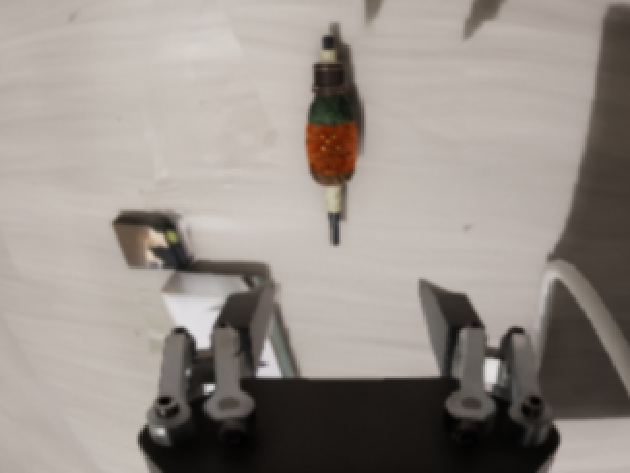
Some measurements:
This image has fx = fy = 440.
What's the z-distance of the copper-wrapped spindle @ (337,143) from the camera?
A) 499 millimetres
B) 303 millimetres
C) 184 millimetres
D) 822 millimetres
B) 303 millimetres
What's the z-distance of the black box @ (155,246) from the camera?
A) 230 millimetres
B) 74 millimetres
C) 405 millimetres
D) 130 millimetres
C) 405 millimetres
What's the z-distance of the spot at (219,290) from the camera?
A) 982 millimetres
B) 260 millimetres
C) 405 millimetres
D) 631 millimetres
C) 405 millimetres
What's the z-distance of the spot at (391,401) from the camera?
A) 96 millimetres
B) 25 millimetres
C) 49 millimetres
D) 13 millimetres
A) 96 millimetres
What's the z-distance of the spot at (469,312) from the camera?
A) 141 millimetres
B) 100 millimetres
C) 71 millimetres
A) 141 millimetres
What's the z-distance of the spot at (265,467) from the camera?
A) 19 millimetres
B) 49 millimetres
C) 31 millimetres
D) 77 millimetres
D) 77 millimetres
